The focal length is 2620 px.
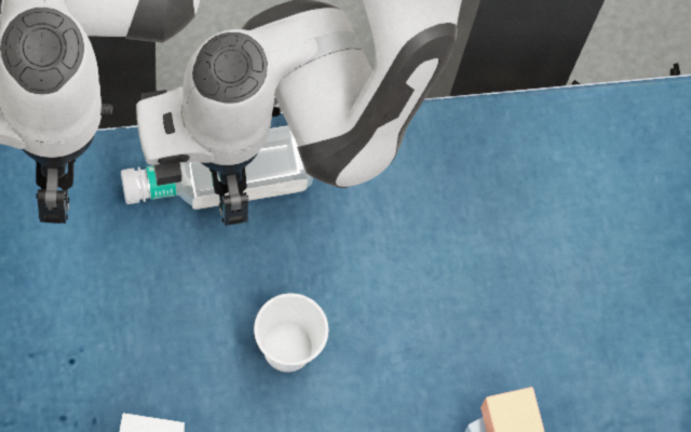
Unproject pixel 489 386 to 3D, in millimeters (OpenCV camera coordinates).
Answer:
(152, 179, 2749)

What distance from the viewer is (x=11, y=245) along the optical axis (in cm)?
275.7

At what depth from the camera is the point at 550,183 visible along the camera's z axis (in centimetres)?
281.4

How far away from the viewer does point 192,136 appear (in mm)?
2554

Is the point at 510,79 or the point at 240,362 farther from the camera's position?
the point at 510,79

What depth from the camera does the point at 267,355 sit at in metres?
2.653

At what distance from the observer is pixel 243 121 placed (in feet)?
8.102

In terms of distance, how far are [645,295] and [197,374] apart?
19.06 inches

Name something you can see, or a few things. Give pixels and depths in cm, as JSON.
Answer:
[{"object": "white cap", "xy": [132, 196], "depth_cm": 273.7}, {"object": "white paper cup", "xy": [283, 339], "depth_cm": 274.2}]

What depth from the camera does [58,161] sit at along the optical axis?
92.80 inches

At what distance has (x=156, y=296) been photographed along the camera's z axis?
2.752m

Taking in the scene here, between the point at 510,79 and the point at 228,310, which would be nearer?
the point at 228,310

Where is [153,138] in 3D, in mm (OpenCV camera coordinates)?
(-188, -76, 2571)

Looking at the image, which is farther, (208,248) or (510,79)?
(510,79)

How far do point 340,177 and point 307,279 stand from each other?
305mm

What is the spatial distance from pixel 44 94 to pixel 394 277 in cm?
69.6

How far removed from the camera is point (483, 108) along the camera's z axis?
2.832m

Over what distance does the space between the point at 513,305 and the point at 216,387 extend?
1.073ft
